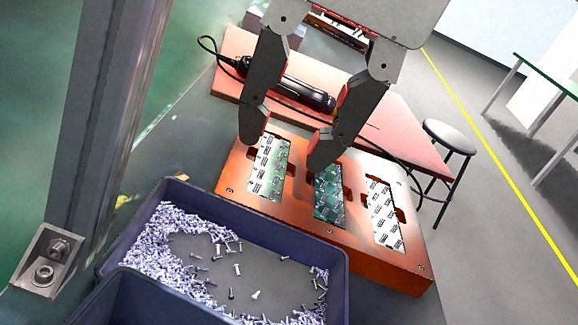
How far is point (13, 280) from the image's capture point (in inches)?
12.61

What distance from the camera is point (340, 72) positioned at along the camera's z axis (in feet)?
3.66

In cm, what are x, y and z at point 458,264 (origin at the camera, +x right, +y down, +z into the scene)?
(83.2, 50.3, 210.6)

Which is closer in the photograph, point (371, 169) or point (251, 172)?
point (251, 172)

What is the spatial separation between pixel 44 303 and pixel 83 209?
7.5cm

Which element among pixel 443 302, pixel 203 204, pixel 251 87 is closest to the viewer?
pixel 203 204

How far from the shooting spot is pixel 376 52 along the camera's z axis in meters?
0.47

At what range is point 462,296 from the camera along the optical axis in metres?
1.91

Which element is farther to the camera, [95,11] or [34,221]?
[34,221]

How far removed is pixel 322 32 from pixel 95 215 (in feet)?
4.13

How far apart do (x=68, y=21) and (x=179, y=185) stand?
0.46 metres

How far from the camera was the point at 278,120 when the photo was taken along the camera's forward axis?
75.0cm

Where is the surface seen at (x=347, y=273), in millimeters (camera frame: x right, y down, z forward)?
(59, 113, 436)

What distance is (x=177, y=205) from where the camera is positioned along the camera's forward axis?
455 mm

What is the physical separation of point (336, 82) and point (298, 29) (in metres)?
0.22

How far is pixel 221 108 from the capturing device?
698 mm

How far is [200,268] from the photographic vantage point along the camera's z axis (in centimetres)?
40.2
